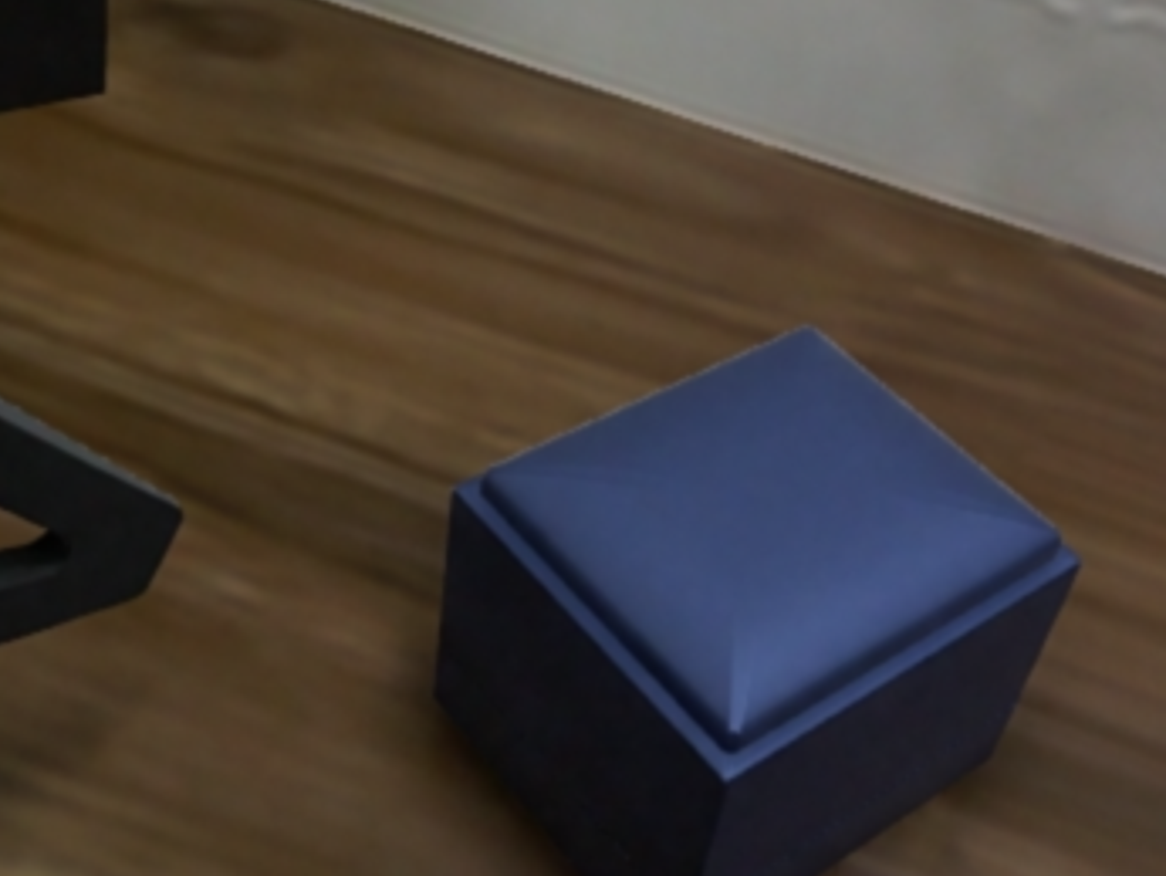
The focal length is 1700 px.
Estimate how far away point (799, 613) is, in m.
0.212
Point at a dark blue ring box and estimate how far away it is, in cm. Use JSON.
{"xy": [762, 711], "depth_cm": 20.3}
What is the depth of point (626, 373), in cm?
32.5
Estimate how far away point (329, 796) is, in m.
0.248
